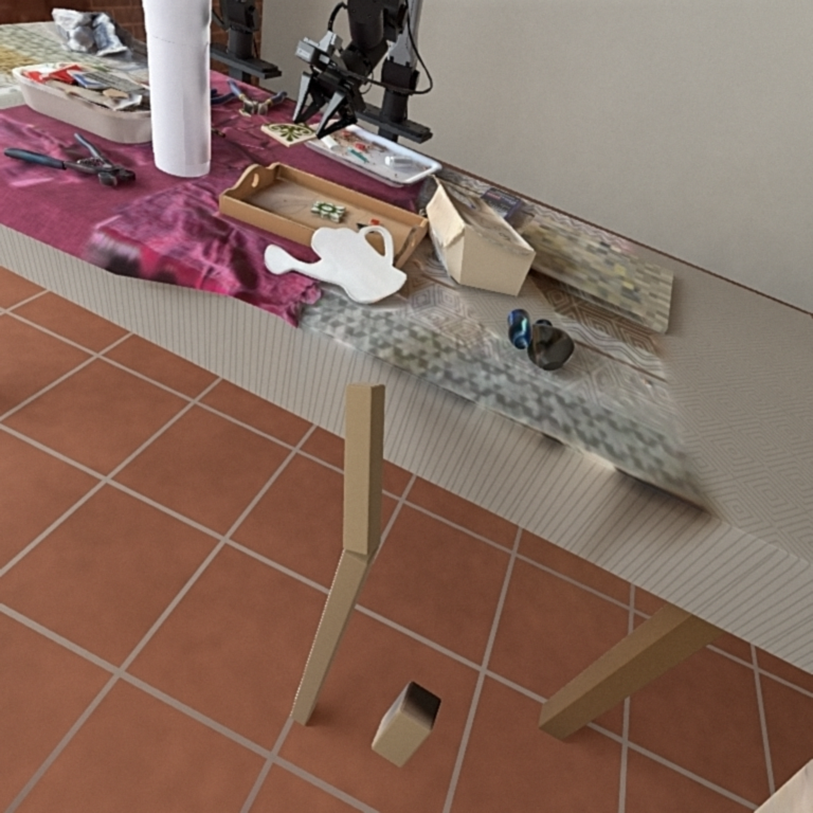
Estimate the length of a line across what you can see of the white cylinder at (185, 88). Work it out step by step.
Real span ≈ 8.5 cm
Edge pixels: (150, 88), (209, 88)
Span in the image = 209 - 150 = 59 px
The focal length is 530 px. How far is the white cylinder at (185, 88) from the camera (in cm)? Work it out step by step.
Distance = focal length × real span / span in the image = 530 × 8.5 / 59 = 76.4 cm
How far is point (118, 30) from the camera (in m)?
1.251
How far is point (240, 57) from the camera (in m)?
1.404
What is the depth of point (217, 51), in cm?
141.3
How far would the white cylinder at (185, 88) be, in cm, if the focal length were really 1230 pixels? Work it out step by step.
Distance = focal length × real span / span in the image = 1230 × 8.5 / 59 = 177.2 cm
